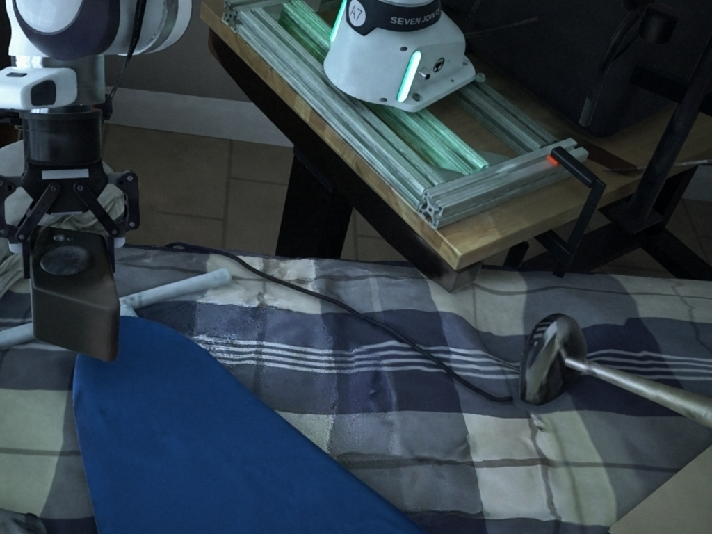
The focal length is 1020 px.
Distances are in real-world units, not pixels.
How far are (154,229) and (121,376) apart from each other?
4.058 feet

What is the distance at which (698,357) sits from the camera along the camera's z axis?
1318 millimetres

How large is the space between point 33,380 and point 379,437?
0.38 meters

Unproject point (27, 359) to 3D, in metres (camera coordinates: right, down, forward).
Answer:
(-0.364, 0.103, 1.126)

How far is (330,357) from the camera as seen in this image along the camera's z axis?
1.21 m

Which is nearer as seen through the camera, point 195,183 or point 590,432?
point 590,432

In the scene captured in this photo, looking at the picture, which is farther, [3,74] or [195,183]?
[195,183]

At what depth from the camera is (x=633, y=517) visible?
1.09 m

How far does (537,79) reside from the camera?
4.960ft

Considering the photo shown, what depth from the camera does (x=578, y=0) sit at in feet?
4.79

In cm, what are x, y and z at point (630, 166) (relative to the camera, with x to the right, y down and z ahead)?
(39.7, -14.5, 146.9)

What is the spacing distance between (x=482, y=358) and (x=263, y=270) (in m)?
0.31

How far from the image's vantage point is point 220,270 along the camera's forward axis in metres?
1.28

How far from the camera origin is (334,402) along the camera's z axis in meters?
1.16

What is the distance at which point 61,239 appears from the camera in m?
1.04

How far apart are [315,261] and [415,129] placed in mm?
225

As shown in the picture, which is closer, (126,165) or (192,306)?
(192,306)
